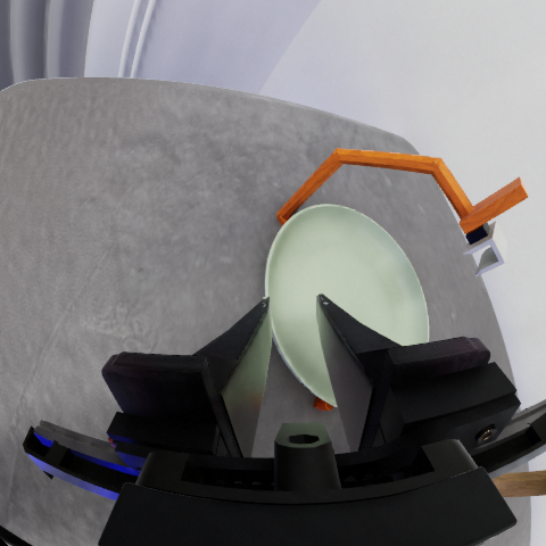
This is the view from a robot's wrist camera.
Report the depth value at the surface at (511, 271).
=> 42.2 centimetres.
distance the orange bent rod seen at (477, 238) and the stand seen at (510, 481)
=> 35.3 centimetres.
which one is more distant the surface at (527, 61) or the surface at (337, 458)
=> The surface at (527, 61).
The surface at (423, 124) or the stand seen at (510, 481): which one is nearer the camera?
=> The stand seen at (510, 481).
